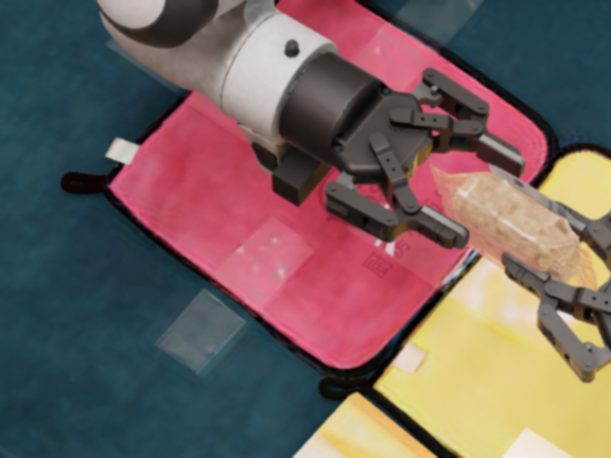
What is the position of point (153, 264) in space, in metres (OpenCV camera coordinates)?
(-0.127, 0.030, 1.727)

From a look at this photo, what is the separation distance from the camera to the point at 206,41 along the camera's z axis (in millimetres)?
1532

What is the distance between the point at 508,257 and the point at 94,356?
15.87 inches

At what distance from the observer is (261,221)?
1.730 meters

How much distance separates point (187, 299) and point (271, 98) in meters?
0.263

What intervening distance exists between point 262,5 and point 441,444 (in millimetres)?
377

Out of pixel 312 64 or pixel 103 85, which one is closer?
pixel 312 64

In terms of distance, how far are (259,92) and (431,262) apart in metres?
0.264

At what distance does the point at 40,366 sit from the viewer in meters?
1.699

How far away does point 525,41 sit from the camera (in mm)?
1779

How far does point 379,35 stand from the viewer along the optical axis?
5.879 feet

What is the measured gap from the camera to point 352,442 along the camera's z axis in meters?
1.640

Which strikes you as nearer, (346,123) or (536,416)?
(346,123)

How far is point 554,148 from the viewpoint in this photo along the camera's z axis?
5.680 feet

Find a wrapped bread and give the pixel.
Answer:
[543, 245]

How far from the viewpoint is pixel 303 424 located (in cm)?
165.7

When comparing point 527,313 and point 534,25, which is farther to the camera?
point 534,25

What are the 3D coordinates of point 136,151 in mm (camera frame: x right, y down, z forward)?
(-145, -67, 1767)
